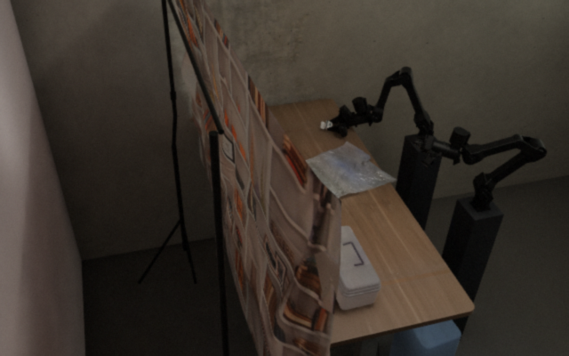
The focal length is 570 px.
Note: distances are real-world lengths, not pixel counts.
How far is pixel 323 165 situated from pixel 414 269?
0.670m

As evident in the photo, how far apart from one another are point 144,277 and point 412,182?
1.542 metres

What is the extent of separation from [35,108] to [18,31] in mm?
331

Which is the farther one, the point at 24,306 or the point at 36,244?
the point at 36,244

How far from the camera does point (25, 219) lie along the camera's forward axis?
1.916 metres

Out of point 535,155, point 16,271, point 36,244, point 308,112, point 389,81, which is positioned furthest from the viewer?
point 308,112

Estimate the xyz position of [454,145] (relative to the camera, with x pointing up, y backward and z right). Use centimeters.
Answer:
(12.6, -220.8, 65.9)

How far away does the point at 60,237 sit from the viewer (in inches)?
103.40

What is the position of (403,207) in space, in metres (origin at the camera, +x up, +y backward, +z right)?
(-0.125, -2.396, 0.498)

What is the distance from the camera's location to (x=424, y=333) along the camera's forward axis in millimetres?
2476

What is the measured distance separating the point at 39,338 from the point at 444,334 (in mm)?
1621

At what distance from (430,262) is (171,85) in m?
1.341

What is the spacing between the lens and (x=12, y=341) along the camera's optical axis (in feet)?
4.869

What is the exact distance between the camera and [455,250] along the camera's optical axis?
253.4 centimetres

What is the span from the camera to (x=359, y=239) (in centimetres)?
224.0

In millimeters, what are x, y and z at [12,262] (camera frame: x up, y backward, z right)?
(-242, -1640, -781)

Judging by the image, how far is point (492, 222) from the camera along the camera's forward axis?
2.388 m

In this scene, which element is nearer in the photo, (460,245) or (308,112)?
(460,245)

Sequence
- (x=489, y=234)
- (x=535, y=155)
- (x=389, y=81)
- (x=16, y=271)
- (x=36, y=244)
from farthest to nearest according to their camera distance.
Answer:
(x=389, y=81), (x=489, y=234), (x=535, y=155), (x=36, y=244), (x=16, y=271)

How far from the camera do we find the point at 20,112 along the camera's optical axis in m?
2.169

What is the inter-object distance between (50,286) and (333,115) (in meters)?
1.575

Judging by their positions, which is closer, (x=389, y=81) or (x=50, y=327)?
(x=50, y=327)

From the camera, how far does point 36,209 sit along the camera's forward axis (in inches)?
84.31
